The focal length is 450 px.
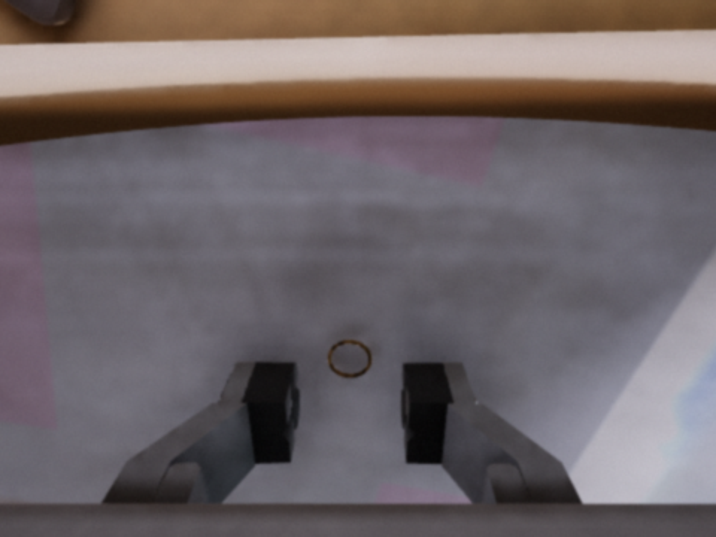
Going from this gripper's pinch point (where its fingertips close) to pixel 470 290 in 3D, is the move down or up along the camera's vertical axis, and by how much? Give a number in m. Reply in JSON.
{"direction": "up", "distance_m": 0.023}

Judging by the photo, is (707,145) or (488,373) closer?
(707,145)

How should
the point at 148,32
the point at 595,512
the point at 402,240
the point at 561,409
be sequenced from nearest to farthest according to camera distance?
the point at 595,512
the point at 148,32
the point at 402,240
the point at 561,409

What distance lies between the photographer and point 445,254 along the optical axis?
4.45 inches

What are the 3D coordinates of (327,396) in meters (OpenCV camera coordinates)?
(-0.009, 0.038, 0.134)

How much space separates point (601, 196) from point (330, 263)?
2.68 inches

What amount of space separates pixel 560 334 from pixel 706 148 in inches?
2.20

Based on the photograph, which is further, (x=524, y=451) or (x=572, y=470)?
(x=572, y=470)

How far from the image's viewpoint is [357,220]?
4.32 inches

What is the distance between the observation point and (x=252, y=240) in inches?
4.44

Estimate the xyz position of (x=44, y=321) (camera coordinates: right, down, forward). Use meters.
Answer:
(-0.087, 0.015, 0.124)

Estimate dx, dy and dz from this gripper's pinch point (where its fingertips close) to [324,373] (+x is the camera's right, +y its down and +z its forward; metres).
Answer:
(-0.008, 0.002, 0.014)

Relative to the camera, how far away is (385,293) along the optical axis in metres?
0.118

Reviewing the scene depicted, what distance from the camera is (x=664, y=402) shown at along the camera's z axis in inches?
5.14

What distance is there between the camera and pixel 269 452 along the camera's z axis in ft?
0.332

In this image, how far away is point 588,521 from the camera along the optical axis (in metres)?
0.060

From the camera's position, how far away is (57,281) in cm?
11.9

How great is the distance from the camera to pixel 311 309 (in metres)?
0.121

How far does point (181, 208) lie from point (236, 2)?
48 mm

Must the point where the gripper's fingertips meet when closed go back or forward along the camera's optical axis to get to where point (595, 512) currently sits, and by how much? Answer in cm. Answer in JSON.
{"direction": "back", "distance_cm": 5.4}

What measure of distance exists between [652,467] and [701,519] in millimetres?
99

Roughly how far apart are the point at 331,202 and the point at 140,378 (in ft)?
0.259

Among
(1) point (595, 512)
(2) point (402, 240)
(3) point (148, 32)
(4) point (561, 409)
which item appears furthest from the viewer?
(4) point (561, 409)

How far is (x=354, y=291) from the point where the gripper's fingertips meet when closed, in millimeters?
23

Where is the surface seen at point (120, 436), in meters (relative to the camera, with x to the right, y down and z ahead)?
(-0.075, 0.053, 0.142)

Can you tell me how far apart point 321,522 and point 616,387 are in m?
0.106

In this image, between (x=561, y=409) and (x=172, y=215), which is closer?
(x=172, y=215)
